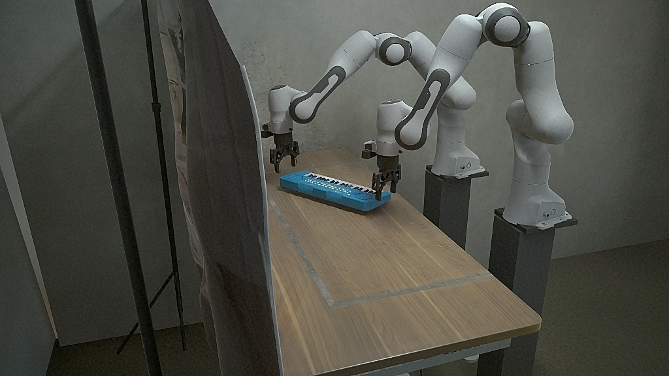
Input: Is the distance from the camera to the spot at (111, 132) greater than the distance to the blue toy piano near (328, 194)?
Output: No
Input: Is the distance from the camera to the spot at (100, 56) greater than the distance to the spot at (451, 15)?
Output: No
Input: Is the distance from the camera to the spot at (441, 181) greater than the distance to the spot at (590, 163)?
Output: No
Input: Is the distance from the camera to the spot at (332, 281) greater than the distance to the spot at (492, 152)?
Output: No
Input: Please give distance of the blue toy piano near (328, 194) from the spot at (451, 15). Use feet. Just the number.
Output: 3.9
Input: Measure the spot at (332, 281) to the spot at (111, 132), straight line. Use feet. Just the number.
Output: 2.4
